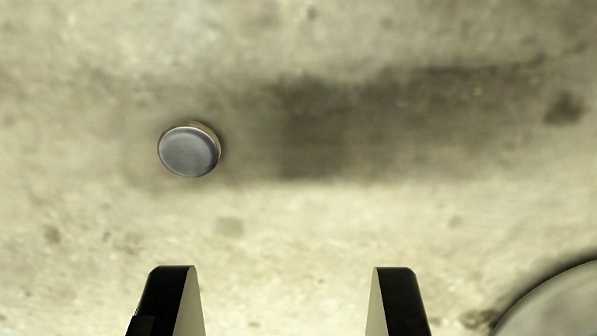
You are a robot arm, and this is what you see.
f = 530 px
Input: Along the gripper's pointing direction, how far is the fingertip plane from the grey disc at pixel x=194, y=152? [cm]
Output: about 4.8 centimeters
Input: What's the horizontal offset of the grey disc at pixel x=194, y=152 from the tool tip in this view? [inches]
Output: 0.9 inches left
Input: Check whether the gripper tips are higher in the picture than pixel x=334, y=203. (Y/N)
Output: N
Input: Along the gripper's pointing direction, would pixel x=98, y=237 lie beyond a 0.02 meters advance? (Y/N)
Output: Y
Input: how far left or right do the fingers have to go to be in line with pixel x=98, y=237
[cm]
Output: 5.3 centimeters left
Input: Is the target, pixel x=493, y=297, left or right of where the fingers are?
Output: right
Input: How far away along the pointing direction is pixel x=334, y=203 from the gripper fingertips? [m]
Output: about 0.052 meters
